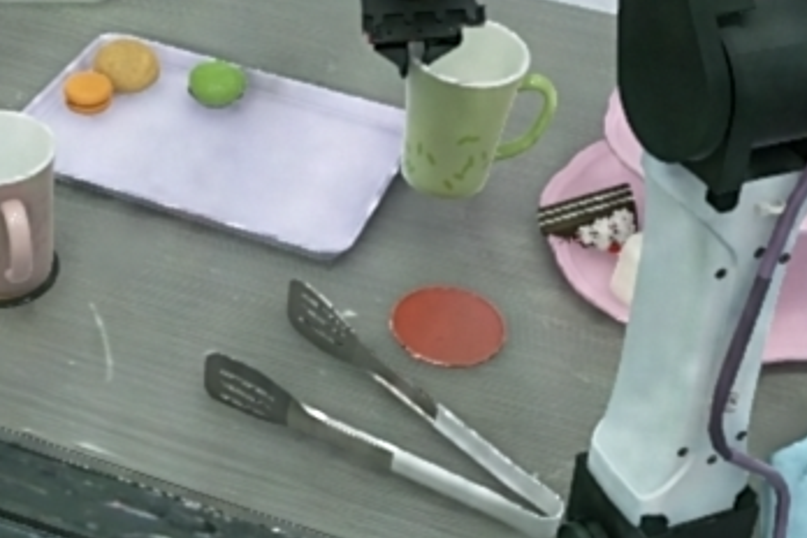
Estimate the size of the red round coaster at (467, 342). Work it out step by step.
Physical size ≈ 8.3 cm
Opposite edges: (389, 326), (504, 326)
Apparent size = 504 − 389 = 115 px
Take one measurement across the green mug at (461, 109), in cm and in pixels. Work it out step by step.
Physical size ≈ 10.3 cm
Opposite edges: (406, 106), (551, 115)
Apparent size = √((551 − 406)² + (115 − 106)²) = 145 px
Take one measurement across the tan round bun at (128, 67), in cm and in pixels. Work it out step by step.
Physical size ≈ 5.5 cm
Opposite edges: (106, 42), (147, 88)
Apparent size = √((147 − 106)² + (88 − 42)²) = 62 px
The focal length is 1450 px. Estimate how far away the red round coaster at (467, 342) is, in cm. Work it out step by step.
Distance = focal length × physical size ÷ apparent size = 1450 × 8.3 ÷ 115 = 104.7 cm
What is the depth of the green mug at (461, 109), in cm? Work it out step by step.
Distance = focal length × physical size ÷ apparent size = 1450 × 10.3 ÷ 145 = 103.0 cm
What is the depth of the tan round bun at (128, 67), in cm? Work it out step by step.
Distance = focal length × physical size ÷ apparent size = 1450 × 5.5 ÷ 62 = 128.6 cm
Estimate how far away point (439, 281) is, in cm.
107.7
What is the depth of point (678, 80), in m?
0.567
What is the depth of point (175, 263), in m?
1.078
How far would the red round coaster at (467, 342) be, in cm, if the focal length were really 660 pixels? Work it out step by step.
Distance = focal length × physical size ÷ apparent size = 660 × 8.3 ÷ 115 = 47.6 cm
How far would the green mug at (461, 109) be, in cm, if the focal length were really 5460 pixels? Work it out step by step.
Distance = focal length × physical size ÷ apparent size = 5460 × 10.3 ÷ 145 = 387.8 cm
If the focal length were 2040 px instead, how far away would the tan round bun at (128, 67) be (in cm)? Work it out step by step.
Distance = focal length × physical size ÷ apparent size = 2040 × 5.5 ÷ 62 = 181.0 cm
